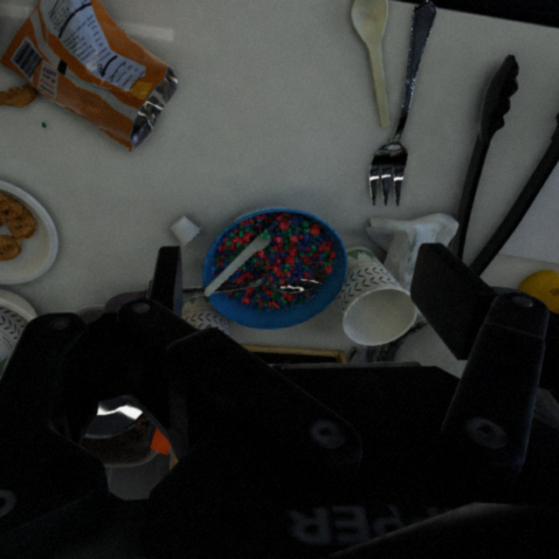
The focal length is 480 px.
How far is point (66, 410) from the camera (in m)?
0.12
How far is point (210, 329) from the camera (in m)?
0.10
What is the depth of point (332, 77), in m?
0.51
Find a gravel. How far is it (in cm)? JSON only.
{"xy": [290, 256], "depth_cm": 58.8}
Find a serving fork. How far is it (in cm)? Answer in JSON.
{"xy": [426, 9], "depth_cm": 47.4}
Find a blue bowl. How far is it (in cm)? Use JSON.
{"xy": [223, 307], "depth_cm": 61.1}
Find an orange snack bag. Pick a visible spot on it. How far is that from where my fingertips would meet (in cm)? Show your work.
Where the fingertips would meet: pixel (292, 256), depth ≈ 17.3 cm
Orange snack bag: pixel (84, 80), depth ≈ 43.5 cm
Ahead = object depth − fingertip depth = 43.5 − 17.3 = 26.2 cm
Right of the fingertips ≈ -15.0 cm
Down from the fingertips ≈ -17.3 cm
Distance = √(ahead² + right² + down²) = √(26.2² + (-15.0)² + (-17.3)²) = 34.8 cm
